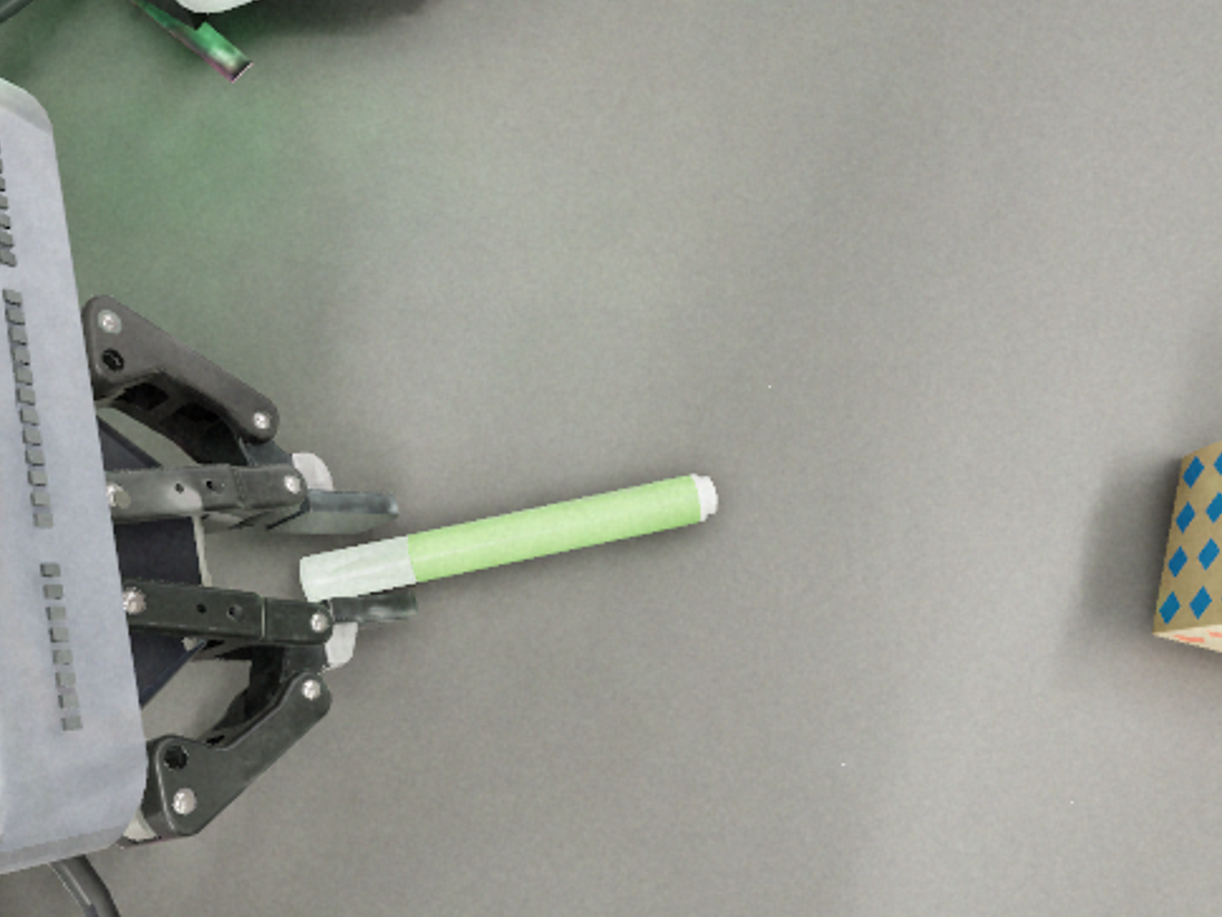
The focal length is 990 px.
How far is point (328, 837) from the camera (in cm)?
31.1
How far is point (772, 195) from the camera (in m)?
0.34
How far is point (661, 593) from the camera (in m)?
0.32
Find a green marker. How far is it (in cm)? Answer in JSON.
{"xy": [520, 542], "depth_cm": 31.0}
